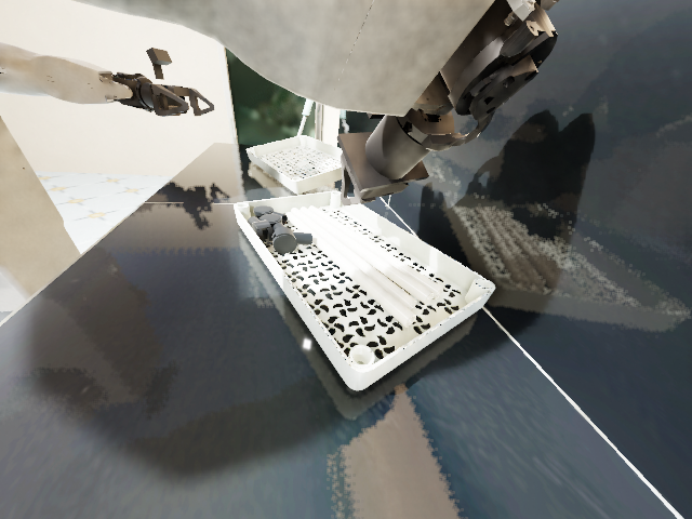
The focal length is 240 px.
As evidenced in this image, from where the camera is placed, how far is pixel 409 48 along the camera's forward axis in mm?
123

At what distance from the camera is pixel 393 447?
16.3 cm

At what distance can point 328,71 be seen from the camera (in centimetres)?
12.8

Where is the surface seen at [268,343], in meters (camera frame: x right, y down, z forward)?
(-0.071, 0.077, 0.219)

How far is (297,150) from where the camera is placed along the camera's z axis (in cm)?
75.7

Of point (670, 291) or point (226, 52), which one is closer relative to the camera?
point (670, 291)

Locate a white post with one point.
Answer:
[425, 283]

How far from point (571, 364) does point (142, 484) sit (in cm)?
31.7

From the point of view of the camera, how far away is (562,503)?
14.8 centimetres

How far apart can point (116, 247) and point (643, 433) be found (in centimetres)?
54.4

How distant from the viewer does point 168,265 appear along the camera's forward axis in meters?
0.29

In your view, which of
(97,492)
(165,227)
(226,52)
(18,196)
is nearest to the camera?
(97,492)

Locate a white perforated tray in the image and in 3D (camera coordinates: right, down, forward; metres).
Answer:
(433, 261), at (0.120, 0.002, 0.329)

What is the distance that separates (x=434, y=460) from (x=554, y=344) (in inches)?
5.97

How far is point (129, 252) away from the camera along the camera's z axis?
0.31 m

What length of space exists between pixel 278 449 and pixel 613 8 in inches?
14.98

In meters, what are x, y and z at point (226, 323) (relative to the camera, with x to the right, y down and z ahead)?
(-0.116, 0.063, 0.232)

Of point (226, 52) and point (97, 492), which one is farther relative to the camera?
point (226, 52)

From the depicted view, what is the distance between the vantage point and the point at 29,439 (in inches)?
5.78
